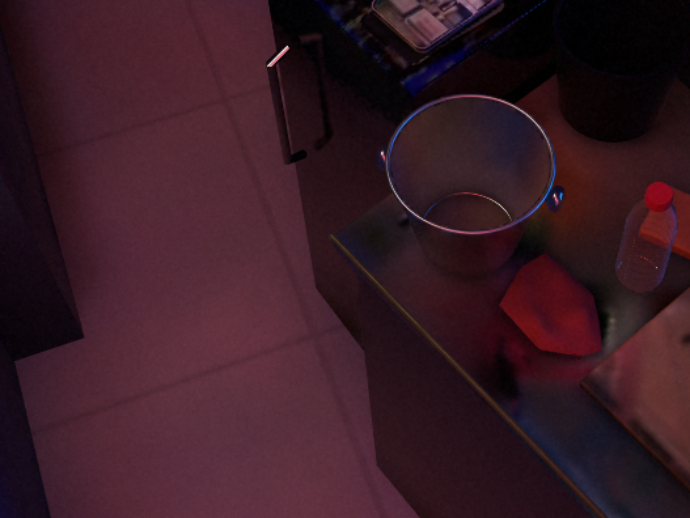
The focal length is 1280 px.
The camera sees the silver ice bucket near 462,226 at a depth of 5.3 ft.
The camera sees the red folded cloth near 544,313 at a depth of 5.0 ft.
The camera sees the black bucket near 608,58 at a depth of 5.6 ft.
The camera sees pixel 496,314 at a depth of 5.1 ft.
